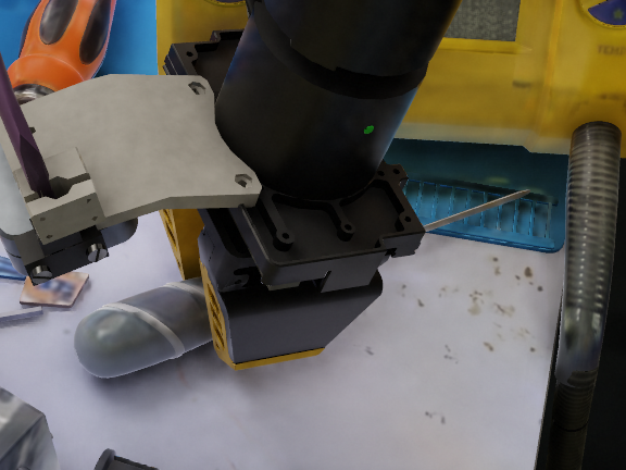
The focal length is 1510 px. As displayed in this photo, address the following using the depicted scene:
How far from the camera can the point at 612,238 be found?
548 mm

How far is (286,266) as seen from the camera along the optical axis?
454mm

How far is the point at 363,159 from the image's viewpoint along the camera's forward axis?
0.469m

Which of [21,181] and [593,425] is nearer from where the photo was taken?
[21,181]

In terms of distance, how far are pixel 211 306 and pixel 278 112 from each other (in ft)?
0.303

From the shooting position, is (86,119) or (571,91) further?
(571,91)

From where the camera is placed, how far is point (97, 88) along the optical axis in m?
0.474

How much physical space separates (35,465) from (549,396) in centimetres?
96.1

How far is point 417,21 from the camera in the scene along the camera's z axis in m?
0.425

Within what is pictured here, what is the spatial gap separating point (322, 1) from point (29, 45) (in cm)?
20.6

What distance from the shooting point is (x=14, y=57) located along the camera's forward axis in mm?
630

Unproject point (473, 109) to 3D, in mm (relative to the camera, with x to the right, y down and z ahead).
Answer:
(60, -47, 568)

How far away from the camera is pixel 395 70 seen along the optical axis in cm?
43.9

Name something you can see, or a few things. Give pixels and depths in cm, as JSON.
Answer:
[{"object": "dark ribbed cylinder", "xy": [574, 403], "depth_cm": 56.3}]

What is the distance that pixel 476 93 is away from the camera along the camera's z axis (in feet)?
1.839

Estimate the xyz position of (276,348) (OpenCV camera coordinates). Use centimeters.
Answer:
(-1.2, 3.9, 51.6)

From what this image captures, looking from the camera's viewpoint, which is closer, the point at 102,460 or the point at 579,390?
the point at 102,460

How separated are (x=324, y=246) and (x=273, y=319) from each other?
4.1 cm
